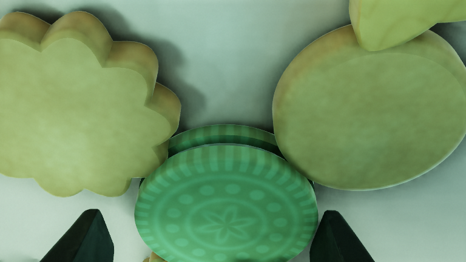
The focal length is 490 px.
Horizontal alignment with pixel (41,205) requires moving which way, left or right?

left

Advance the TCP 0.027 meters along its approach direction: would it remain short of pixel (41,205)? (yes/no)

no

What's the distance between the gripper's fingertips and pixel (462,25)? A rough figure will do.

7 centimeters

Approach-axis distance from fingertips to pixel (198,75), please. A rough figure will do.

1 centimeter

